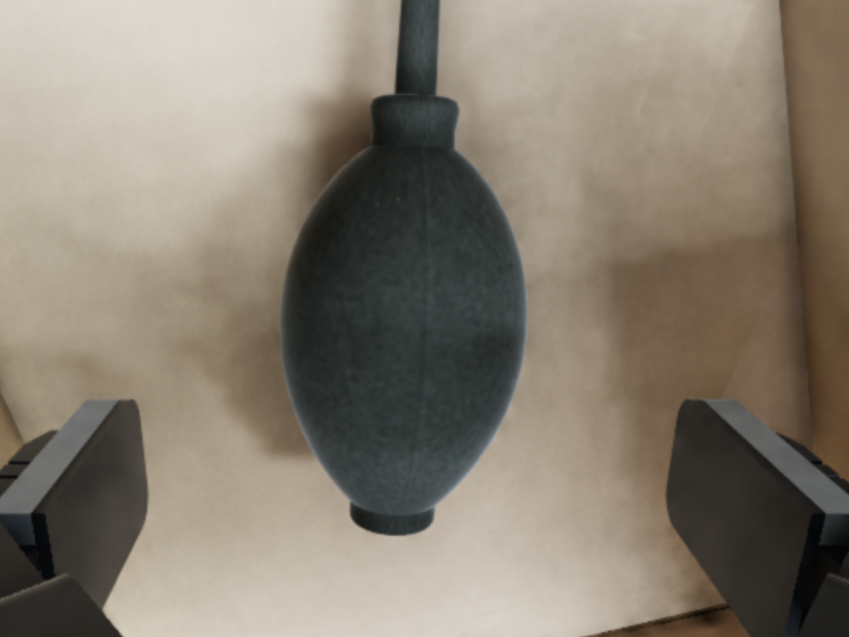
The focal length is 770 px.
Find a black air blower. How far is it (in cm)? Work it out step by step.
Pixel: (390, 227)
Endpoints: (288, 263), (522, 263)
Size in pixels = 522 − 288 = 234 px
True size ≈ 4.7 cm
Depth = focal length × true size / size in pixels = 770 × 4.7 / 234 = 15.5 cm
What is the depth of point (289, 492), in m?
0.216
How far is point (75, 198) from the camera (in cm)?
18.8
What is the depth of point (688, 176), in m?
0.185
